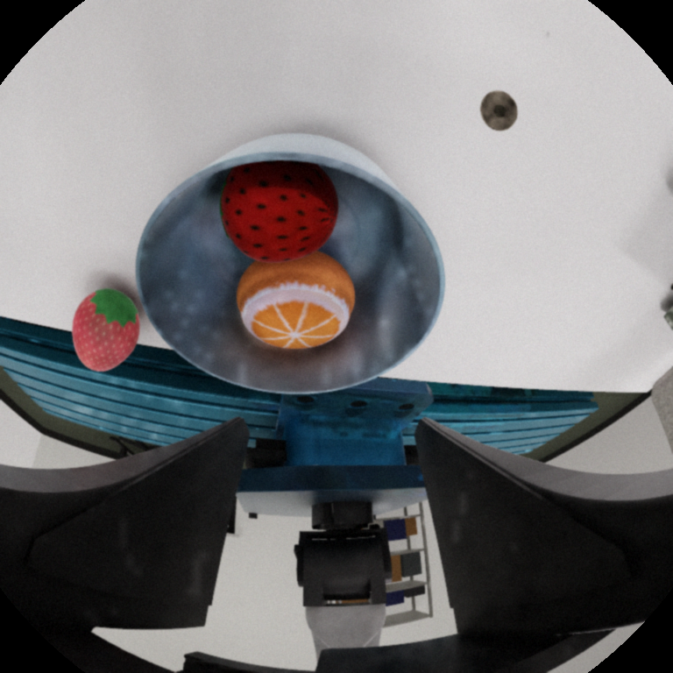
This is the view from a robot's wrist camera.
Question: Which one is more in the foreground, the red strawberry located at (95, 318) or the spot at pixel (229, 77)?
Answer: spot at pixel (229, 77)

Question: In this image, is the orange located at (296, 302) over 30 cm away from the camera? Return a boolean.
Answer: False

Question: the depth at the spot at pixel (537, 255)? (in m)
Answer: 0.145

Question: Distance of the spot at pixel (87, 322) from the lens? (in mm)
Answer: 124

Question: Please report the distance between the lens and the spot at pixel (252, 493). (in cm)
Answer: 20.6

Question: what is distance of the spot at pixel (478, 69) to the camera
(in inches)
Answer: 2.8

